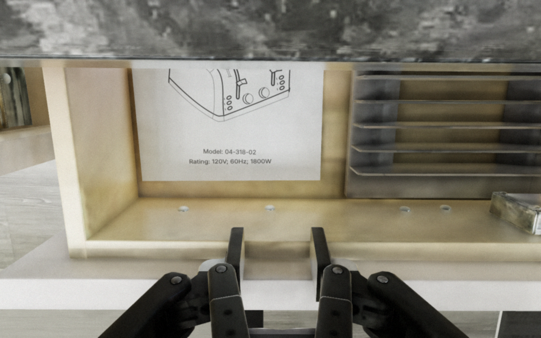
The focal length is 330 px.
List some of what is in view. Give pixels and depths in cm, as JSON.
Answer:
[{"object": "black slotted rack", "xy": [378, 94], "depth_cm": 24.0}]

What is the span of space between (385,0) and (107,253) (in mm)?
190

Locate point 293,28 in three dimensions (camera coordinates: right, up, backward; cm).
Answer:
(0.7, 4.2, -9.8)

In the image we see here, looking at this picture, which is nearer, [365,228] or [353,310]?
[353,310]

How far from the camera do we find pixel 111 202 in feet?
0.73

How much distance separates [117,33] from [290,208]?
0.18 metres

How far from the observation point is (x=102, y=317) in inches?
43.61

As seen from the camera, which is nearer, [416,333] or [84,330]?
[416,333]

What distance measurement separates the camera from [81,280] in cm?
17.3

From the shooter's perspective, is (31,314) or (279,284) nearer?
(279,284)

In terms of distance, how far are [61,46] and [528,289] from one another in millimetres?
241

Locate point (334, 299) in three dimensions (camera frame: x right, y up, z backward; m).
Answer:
(0.023, -0.048, -0.120)

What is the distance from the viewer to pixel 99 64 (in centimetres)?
12.1

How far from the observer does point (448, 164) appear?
0.26m

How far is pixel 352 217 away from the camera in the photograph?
0.23 m

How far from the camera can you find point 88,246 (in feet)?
0.63

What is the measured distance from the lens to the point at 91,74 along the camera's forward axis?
0.641 ft

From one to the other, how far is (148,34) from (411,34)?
0.08 m
